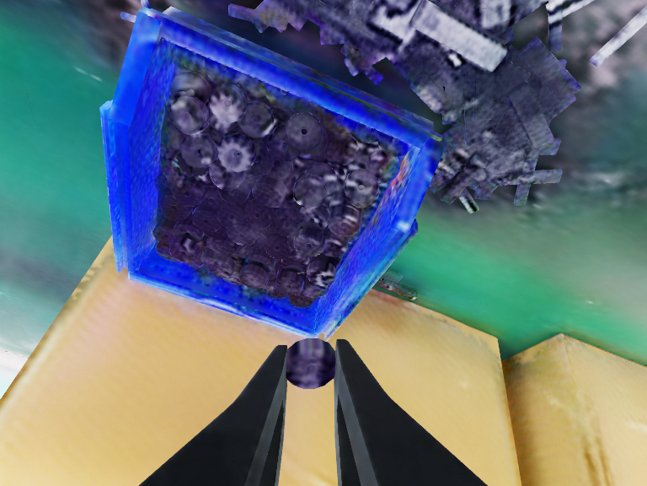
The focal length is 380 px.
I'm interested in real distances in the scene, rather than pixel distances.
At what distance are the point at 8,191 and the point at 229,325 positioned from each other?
19.0 centimetres

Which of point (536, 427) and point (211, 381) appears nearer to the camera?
point (211, 381)

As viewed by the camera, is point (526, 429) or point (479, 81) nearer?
point (479, 81)

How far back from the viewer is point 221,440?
2.48 inches

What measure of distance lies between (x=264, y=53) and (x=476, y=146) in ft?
0.344

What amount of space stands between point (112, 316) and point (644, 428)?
1.133 ft

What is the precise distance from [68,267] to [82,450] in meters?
0.204

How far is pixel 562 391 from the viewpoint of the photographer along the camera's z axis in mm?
264

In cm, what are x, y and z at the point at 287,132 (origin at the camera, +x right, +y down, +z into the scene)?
(-1.4, -4.4, 15.2)

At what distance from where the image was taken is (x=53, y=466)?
0.542ft

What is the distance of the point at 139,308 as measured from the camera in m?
0.215

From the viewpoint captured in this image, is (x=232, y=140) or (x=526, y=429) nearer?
(x=232, y=140)

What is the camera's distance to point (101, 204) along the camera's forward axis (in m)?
0.262

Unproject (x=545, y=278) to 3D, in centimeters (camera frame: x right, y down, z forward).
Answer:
(14.2, 2.3, 24.5)

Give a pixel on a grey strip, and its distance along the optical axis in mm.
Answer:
(469,48), 148 mm

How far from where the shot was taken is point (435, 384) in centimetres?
25.2

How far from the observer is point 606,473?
22.7cm

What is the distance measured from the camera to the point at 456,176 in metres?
0.196

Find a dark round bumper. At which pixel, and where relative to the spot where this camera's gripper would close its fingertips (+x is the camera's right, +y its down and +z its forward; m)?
[318, 368], offset (0.002, 0.001, -0.004)
